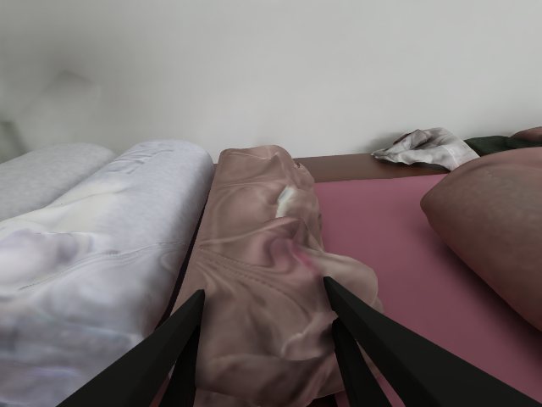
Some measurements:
Input: What distance separates the spot at pixel (x=65, y=184) from the camera?
Output: 23.7 centimetres
Input: When you look at this picture and think about how far things are from the camera, which would you say is nearer, the spot at pixel (x=402, y=219) or the small white cloth at (x=442, y=147)?
Output: the spot at pixel (x=402, y=219)
Input: Could you estimate how far the spot at pixel (x=59, y=347) is from the camera?
Output: 9.6 centimetres
Input: Compute the depth of the spot at pixel (x=128, y=55) in camera coordinates.
Output: 37.7 centimetres
Input: What's the straight distance from the small white cloth at (x=442, y=147) over to the spot at pixel (x=450, y=61)?
Output: 19.3 centimetres
